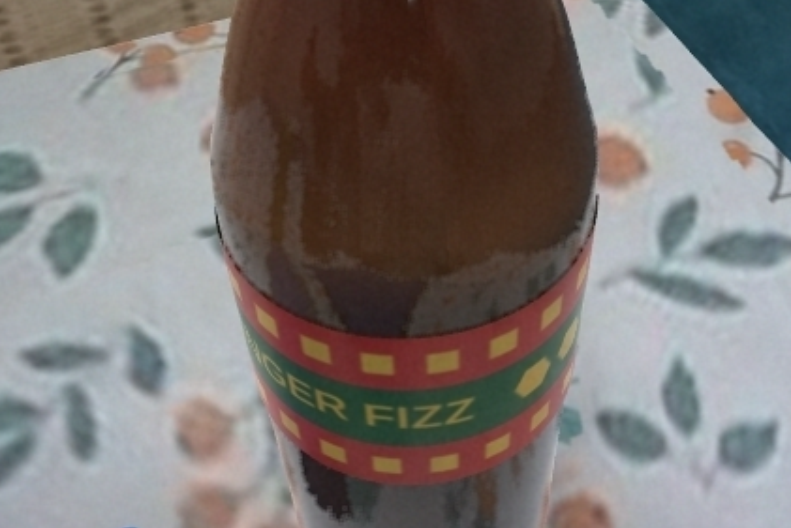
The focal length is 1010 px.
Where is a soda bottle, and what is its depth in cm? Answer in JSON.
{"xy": [354, 130], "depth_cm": 13.0}
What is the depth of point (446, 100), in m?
0.129
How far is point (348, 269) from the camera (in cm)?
14.1
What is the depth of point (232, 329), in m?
0.358
